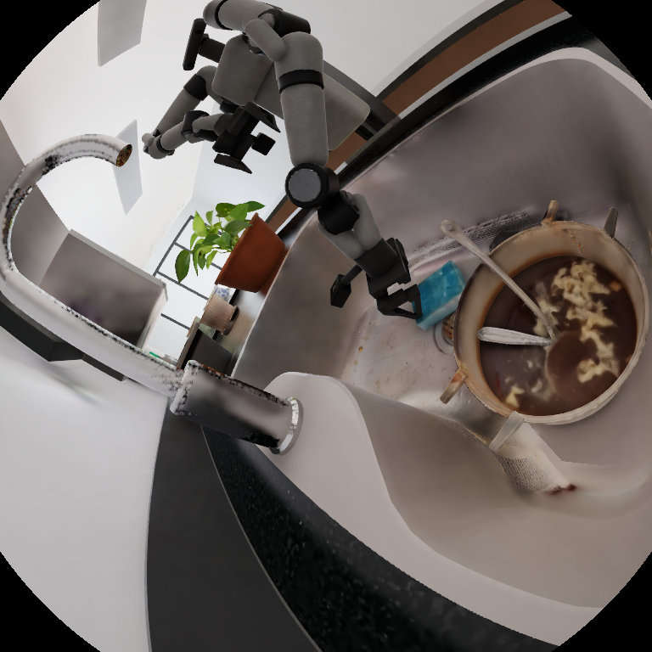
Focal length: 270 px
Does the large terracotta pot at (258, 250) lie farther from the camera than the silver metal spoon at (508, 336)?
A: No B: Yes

B

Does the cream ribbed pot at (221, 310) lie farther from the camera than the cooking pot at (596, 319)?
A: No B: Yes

B

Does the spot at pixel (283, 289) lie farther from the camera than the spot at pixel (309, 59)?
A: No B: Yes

B

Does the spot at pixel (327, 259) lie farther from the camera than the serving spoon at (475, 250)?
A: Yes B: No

A

